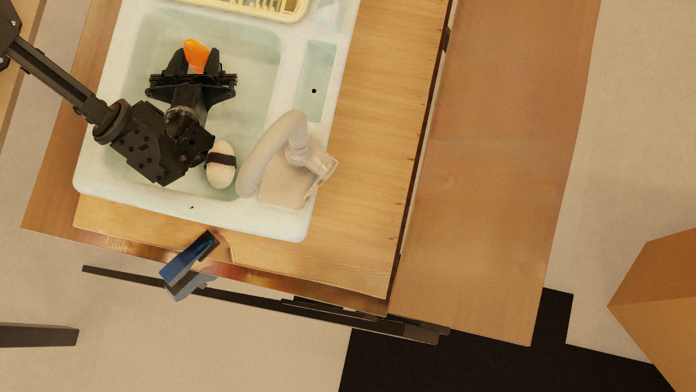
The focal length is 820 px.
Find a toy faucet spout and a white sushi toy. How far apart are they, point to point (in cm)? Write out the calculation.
Toy faucet spout: at (295, 121), depth: about 71.9 cm
White sushi toy: at (226, 161), depth: about 91.8 cm
Offset in the image plane: about 7.5 cm
Depth offset = 91.8 - 71.9 = 19.9 cm
Distance = sqrt(offset in the image plane^2 + depth offset^2) = sqrt(7.5^2 + 19.9^2) = 21.3 cm
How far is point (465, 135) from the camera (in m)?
0.884
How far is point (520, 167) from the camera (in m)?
0.874
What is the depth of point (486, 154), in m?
0.879
